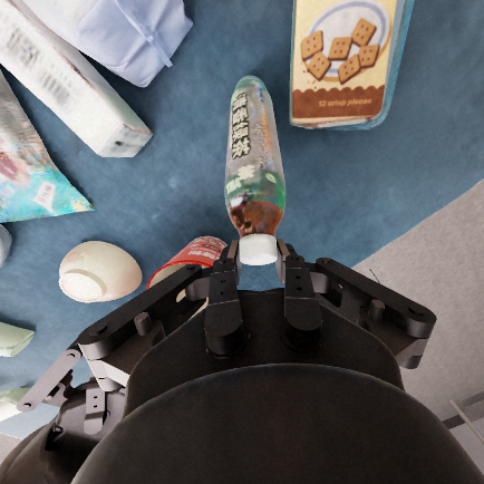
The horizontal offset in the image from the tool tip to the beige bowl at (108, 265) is 0.241 m left.
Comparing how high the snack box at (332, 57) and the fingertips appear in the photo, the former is higher.
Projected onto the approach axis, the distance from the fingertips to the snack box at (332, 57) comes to 0.078 m.
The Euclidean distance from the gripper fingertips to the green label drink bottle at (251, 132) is 0.109 m.
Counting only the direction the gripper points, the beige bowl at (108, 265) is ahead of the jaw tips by 0.132 m.
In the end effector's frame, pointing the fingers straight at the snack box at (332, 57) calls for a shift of 0.076 m right and 0.169 m up.
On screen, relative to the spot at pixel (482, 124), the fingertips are lower.
